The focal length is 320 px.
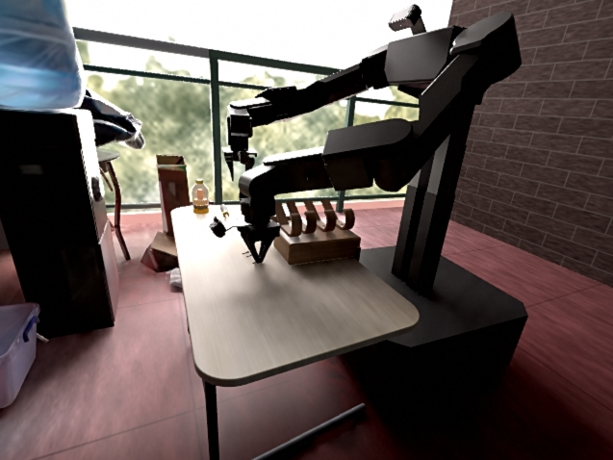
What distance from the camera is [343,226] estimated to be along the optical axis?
827 mm

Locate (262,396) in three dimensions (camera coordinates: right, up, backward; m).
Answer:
(-0.131, -0.504, -0.952)

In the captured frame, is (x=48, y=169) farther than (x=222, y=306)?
Yes

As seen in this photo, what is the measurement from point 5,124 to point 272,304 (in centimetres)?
91.3

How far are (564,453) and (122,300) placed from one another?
1.609 metres

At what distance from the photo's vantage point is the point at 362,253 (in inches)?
54.17

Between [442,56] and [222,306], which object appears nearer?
[222,306]

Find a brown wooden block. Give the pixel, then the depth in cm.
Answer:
(324, 237), 78.5 cm

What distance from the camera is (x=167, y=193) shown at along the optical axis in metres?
1.750

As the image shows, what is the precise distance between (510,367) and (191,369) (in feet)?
3.692

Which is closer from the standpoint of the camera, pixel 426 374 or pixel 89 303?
pixel 426 374

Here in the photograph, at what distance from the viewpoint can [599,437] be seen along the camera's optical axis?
87.1 cm

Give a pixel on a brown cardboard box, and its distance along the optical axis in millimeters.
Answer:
(172, 180), 1749 millimeters

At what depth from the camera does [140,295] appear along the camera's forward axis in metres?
1.413

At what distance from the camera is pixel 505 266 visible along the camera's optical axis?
1.950 m

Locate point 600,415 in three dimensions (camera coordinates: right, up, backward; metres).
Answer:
(0.930, -0.584, -0.942)

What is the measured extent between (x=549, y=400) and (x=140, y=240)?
82.58 inches

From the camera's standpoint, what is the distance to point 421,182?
41.57 inches

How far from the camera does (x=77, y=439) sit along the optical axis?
81.1 cm

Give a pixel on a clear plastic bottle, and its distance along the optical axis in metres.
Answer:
[200,189], 1.023 metres
